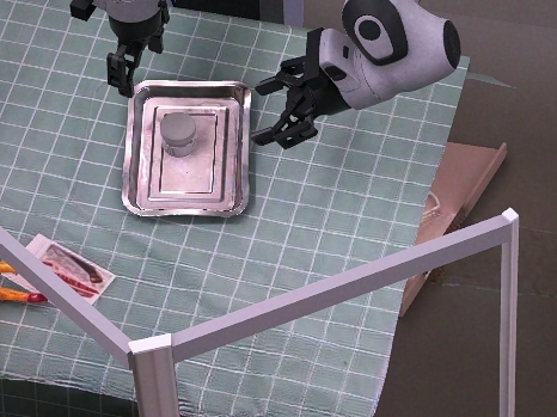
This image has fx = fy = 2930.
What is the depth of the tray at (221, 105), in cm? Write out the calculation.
Real span: about 18.5 cm
Edge pixels: (124, 147), (248, 149)
Span in the image = sqrt((248 - 124)^2 + (149 - 147)^2) = 124 px
Depth = focal length * real span / span in the image = 2930 * 18.5 / 124 = 437.1 cm
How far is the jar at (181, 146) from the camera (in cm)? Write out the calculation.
Real span: about 4.6 cm
Edge pixels: (163, 149), (194, 144)
Span in the image = sqrt((194 - 163)^2 + (149 - 144)^2) = 31 px
Depth = focal length * real span / span in the image = 2930 * 4.6 / 31 = 434.8 cm
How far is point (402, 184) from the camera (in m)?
4.341
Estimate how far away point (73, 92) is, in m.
4.440
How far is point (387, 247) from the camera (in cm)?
427.2
